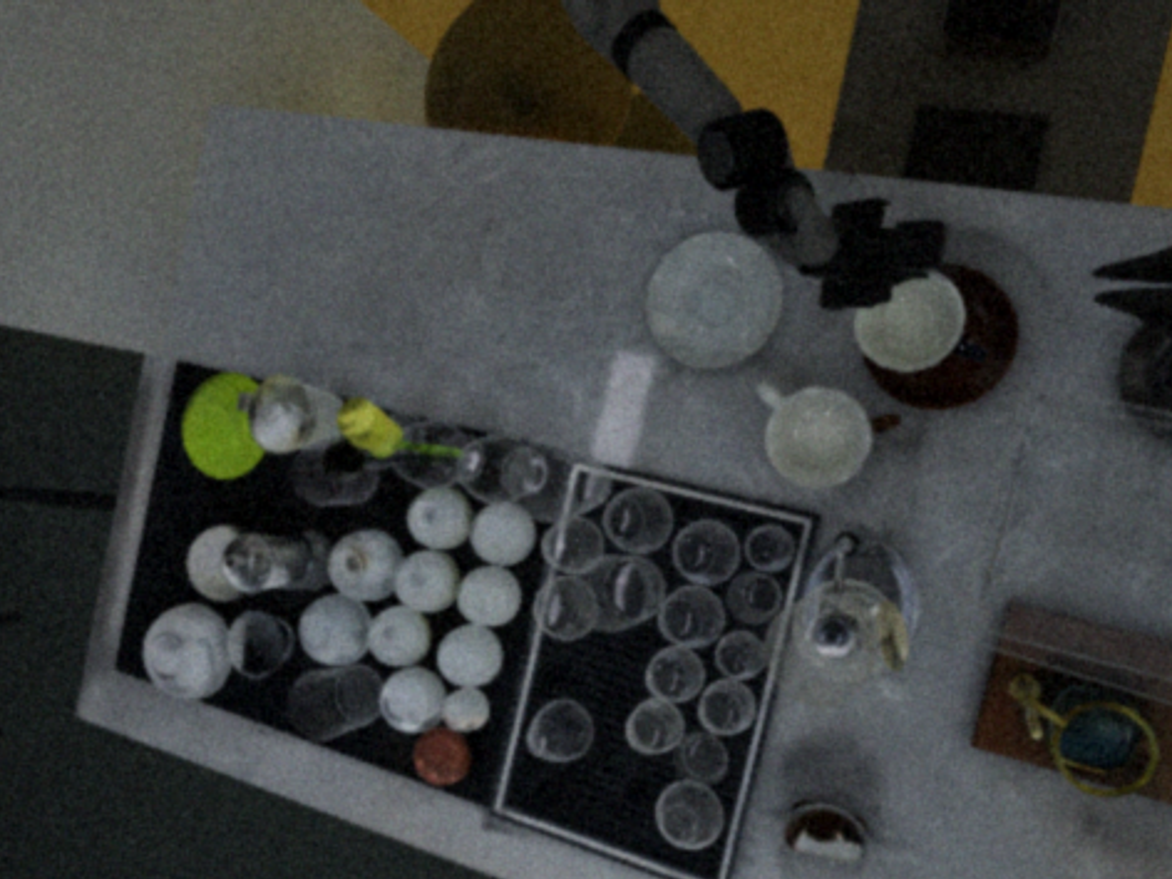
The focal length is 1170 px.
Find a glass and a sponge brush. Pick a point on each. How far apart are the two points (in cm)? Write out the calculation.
Glass: pixel (684, 810), depth ≈ 129.3 cm
Sponge brush: pixel (373, 420), depth ≈ 126.1 cm
Offset across the image ≈ 54.6 cm
Depth offset = 129.3 - 126.1 = 3.2 cm
Distance = √(offset across the image² + depth offset²) = √(54.6² + 3.2²) = 54.7 cm
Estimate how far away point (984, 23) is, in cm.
180.9
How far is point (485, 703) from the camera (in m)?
1.440
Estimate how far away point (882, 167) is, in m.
1.952
